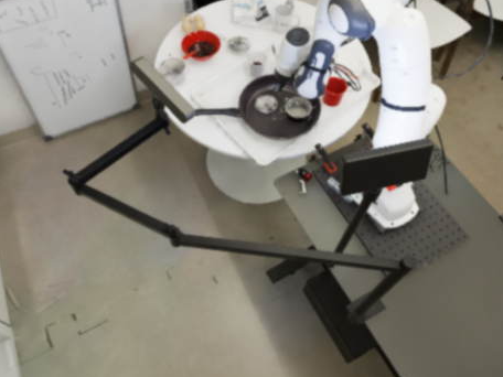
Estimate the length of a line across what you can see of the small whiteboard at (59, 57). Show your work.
Physical size ≈ 57.0 cm
Endpoints: (8, 71), (126, 39)
Size in pixels = sqrt((126 - 8)^2 + (71 - 39)^2) = 122 px
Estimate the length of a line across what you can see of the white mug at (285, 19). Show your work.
Physical size ≈ 12.1 cm
Endpoints: (273, 19), (301, 19)
Size in pixels = 301 - 273 = 28 px
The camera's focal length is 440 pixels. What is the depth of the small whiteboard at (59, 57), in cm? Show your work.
Distance from the camera = focal length * physical size / size in pixels = 440 * 57.0 / 122 = 205.6 cm
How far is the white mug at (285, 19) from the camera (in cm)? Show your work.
Distance from the camera = focal length * physical size / size in pixels = 440 * 12.1 / 28 = 190.1 cm
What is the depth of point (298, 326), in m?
2.02
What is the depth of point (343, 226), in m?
1.39
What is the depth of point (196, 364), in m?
1.92
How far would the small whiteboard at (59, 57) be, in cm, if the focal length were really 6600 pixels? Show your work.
Distance from the camera = focal length * physical size / size in pixels = 6600 * 57.0 / 122 = 3083.6 cm
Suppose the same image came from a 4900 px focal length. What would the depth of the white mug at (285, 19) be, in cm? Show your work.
Distance from the camera = focal length * physical size / size in pixels = 4900 * 12.1 / 28 = 2117.5 cm
